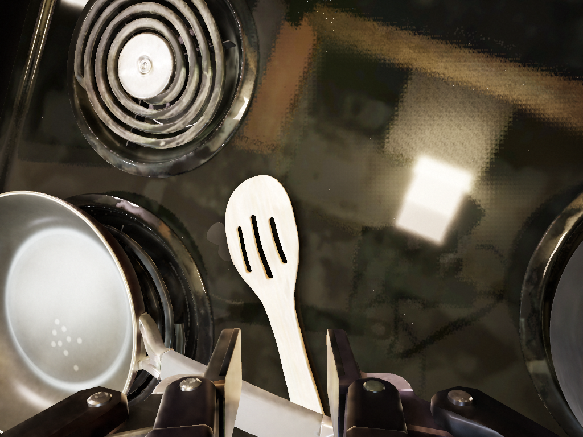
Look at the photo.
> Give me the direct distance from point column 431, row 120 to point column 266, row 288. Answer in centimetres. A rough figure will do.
17 centimetres
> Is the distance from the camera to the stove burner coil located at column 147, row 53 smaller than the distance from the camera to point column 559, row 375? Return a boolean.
False
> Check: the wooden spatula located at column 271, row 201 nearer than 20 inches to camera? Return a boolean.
True
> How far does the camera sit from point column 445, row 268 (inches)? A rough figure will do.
12 inches
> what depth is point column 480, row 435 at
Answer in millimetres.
82 millimetres
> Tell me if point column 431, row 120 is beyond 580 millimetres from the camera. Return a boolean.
False
